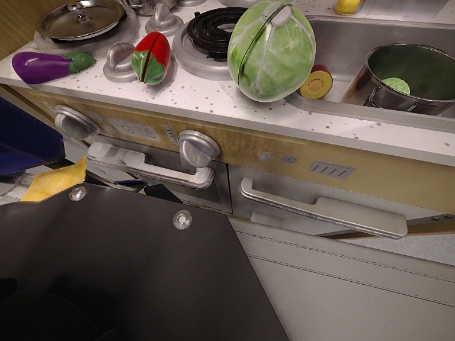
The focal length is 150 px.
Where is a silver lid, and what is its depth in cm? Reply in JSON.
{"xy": [105, 12], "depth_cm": 19.5}
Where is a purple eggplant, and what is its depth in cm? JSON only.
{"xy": [52, 69], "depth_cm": 16.6}
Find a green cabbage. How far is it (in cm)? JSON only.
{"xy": [249, 33], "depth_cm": 9.5}
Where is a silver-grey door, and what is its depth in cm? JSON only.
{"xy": [298, 206], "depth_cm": 22.9}
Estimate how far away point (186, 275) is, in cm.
6.0
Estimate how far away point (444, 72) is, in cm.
16.4
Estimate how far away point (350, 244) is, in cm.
6.7
